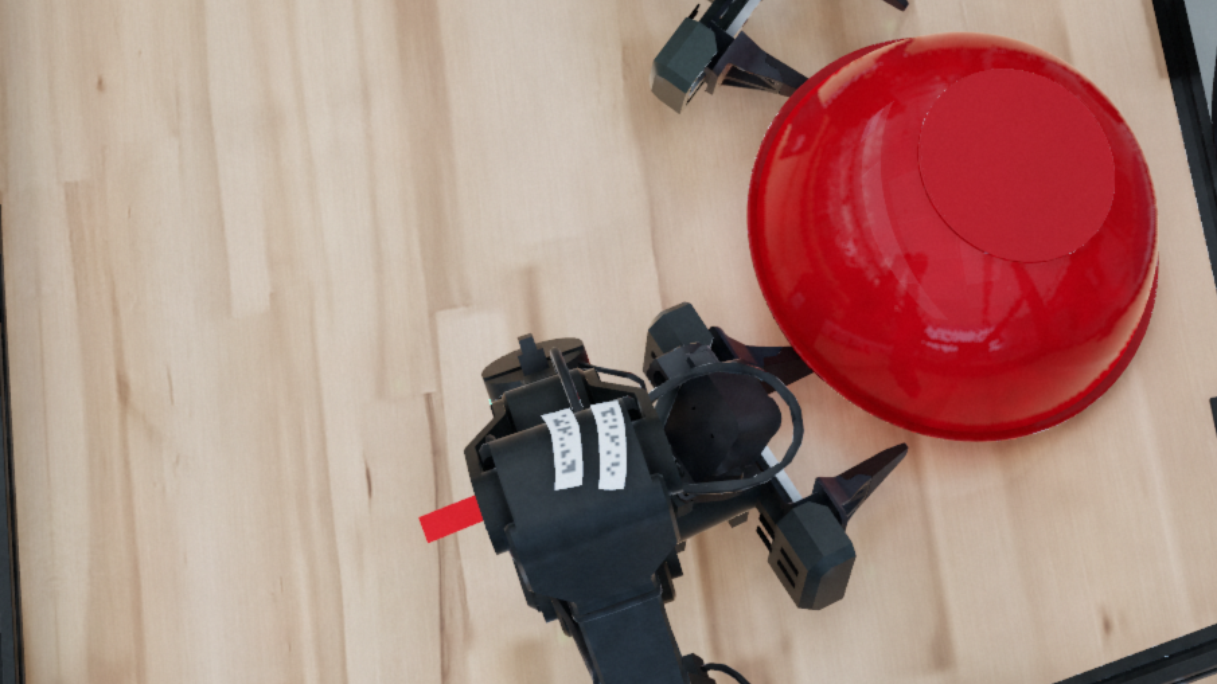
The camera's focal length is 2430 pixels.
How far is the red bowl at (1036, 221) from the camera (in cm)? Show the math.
True size ≈ 23.7 cm
Edges: (747, 237), (1158, 237)
Size in pixels = 1158 - 747 = 411 px
Distance from the camera = focal length × true size / size in pixels = 2430 × 23.7 / 411 = 140.1 cm
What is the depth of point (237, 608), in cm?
141.1
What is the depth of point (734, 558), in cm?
142.4
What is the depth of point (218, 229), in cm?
148.7
